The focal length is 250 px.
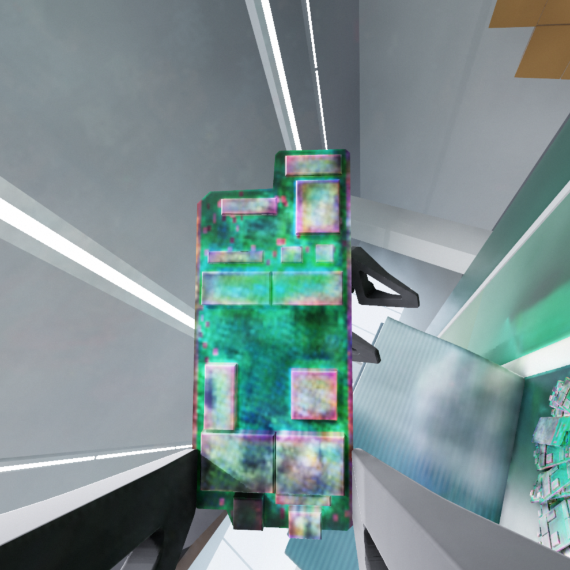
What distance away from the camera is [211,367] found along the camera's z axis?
2.56 inches

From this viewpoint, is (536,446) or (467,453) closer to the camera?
(536,446)

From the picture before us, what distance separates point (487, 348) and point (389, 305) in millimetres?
665

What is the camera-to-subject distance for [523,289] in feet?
1.900

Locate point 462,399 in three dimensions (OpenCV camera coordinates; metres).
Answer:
(0.325, 0.203, 0.443)

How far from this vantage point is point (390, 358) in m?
0.507

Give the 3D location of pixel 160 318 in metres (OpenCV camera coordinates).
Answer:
(-0.366, 0.091, 0.808)

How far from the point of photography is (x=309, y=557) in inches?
16.66

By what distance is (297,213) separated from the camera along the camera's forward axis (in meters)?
0.061

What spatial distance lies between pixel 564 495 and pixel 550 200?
70.5 centimetres

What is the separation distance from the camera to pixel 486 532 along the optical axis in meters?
0.026

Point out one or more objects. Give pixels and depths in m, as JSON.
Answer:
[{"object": "circuit board", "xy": [296, 371], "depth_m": 0.062}]

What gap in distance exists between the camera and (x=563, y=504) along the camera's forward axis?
264 millimetres

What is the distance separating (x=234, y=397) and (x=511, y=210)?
1.362 meters

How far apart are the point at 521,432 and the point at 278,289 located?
56.0 centimetres

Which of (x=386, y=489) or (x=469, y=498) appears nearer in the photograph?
(x=386, y=489)

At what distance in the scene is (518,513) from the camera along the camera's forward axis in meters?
0.341

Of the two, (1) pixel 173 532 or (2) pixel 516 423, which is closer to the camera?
(1) pixel 173 532
